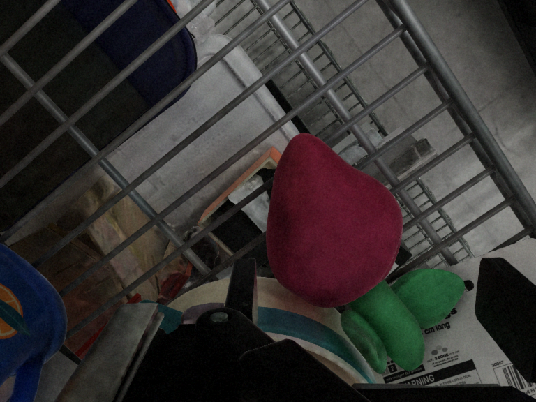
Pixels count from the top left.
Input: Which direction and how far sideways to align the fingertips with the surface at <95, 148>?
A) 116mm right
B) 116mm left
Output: B) 116mm left
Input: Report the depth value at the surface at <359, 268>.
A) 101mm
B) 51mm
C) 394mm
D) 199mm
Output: D) 199mm
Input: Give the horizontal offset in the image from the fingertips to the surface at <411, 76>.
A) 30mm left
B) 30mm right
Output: B) 30mm right
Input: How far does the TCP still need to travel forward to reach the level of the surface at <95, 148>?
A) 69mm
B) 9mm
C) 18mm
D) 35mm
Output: A) 69mm
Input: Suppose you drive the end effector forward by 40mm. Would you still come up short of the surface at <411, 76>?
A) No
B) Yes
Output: B) Yes
